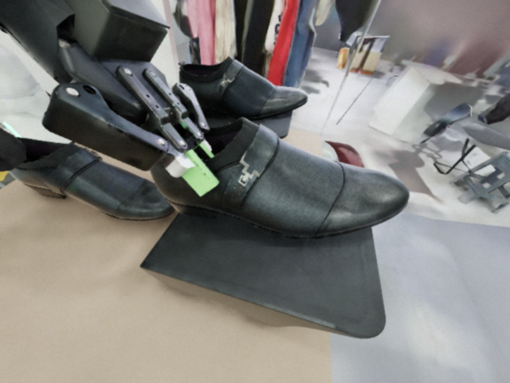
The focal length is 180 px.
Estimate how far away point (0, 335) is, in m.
0.207
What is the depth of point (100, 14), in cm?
10.0
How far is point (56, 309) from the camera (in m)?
0.228
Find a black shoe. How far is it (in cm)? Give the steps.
Location: (272, 198)
Endpoints: (268, 232), (289, 142)
Size in the image = √((289 - 268)² + (232 - 142)²) = 92 px
True size ≈ 9.5 cm
Depth = focal length × true size / size in the image = 180 × 9.5 / 92 = 18.6 cm
